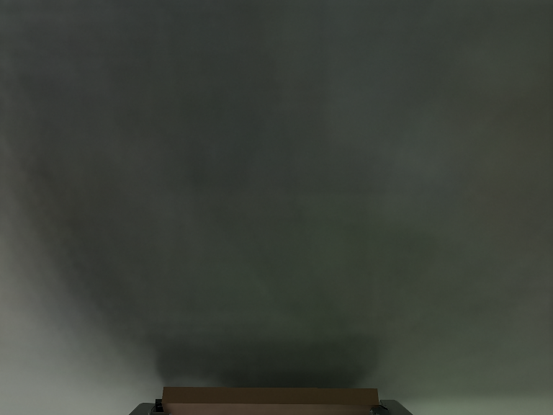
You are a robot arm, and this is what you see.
pixel x=281, y=394 z-depth = 89 mm
depth to pixel x=273, y=413 = 90 mm
dist pixel x=206, y=400 to pixel x=317, y=390 = 15 mm
pixel x=206, y=400 camera depth = 88 mm
direct distance pixel x=348, y=393–pixel x=281, y=394 = 9 mm
pixel x=317, y=390 depth value = 89 mm
pixel x=273, y=413 to pixel x=339, y=406 straight line = 9 mm
pixel x=339, y=406 depth (from camera) = 89 mm
